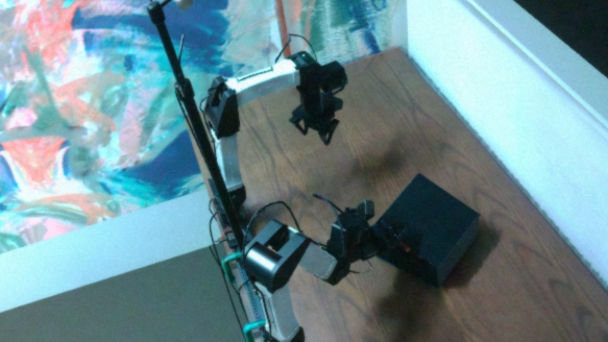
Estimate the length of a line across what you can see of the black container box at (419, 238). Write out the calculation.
Real size ≈ 23.1 cm
Endpoints: (399, 268), (450, 194)
Apparent size = √((450 − 399)² + (268 − 194)²) = 90 px
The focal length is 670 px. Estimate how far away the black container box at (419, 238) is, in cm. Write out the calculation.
Depth = focal length × real size ÷ apparent size = 670 × 23.1 ÷ 90 = 172.0 cm
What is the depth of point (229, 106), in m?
1.629
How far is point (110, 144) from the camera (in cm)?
241.6
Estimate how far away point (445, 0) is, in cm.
197.7
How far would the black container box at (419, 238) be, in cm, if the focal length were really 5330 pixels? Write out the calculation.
Depth = focal length × real size ÷ apparent size = 5330 × 23.1 ÷ 90 = 1368.0 cm
